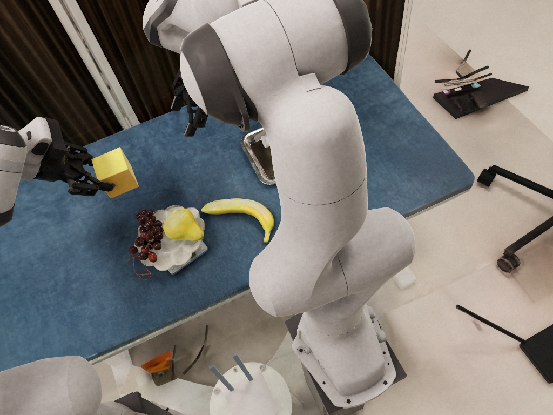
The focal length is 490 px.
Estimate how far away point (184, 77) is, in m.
0.514
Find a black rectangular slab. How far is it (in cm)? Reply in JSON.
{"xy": [484, 98], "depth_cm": 221.2}
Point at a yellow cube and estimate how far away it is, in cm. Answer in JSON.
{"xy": [113, 171], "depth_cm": 106.0}
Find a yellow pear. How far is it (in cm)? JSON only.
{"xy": [179, 228], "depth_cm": 108.1}
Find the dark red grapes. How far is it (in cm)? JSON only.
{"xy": [141, 219], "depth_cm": 111.9}
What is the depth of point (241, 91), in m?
0.498
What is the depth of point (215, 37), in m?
0.489
